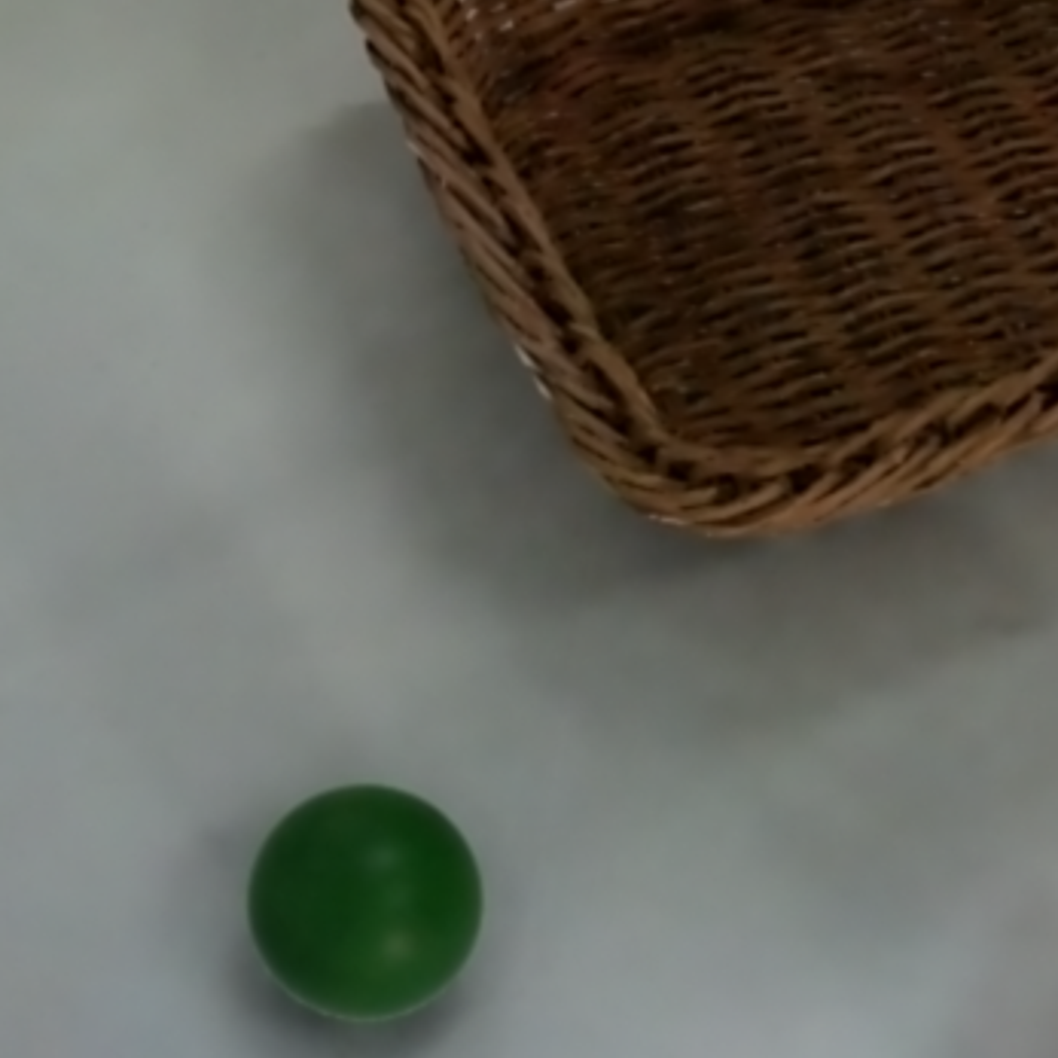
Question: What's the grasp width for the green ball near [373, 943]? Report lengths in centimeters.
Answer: 4.3 cm

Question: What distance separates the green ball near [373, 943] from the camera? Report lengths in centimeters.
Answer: 36.1 cm

